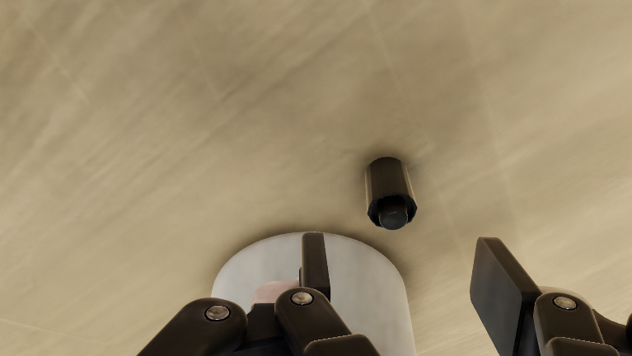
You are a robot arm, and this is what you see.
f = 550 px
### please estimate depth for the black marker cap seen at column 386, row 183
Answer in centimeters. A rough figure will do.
Seen from the camera, the black marker cap seen at column 386, row 183 lies at a depth of 20 centimetres.

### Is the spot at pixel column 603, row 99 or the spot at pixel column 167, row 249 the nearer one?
Checking the spot at pixel column 603, row 99 against the spot at pixel column 167, row 249, the one with less depth is the spot at pixel column 603, row 99.

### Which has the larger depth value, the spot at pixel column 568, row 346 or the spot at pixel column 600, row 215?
When the spot at pixel column 568, row 346 and the spot at pixel column 600, row 215 are compared by camera distance, the farther is the spot at pixel column 600, row 215.

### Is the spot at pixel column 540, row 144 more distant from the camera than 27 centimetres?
nope

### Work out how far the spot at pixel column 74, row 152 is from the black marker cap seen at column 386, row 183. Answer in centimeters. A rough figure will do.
Going straight from the spot at pixel column 74, row 152 to the black marker cap seen at column 386, row 183 covers 12 centimetres.

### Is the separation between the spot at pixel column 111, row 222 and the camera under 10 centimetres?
nope

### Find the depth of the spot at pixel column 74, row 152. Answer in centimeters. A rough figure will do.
The spot at pixel column 74, row 152 is at a depth of 21 centimetres.

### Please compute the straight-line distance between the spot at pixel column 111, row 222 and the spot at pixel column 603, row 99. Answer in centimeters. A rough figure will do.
The distance from the spot at pixel column 111, row 222 to the spot at pixel column 603, row 99 is 20 centimetres.

